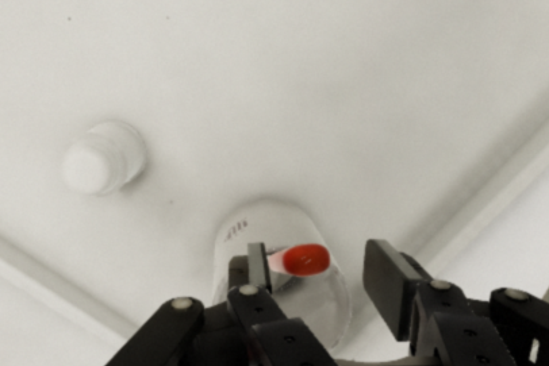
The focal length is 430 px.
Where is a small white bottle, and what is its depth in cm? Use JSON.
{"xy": [107, 142], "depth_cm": 25.3}
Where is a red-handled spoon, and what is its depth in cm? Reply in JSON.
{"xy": [302, 257], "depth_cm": 15.2}
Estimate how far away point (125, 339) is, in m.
0.327
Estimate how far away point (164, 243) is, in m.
0.329
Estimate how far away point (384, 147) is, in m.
0.316
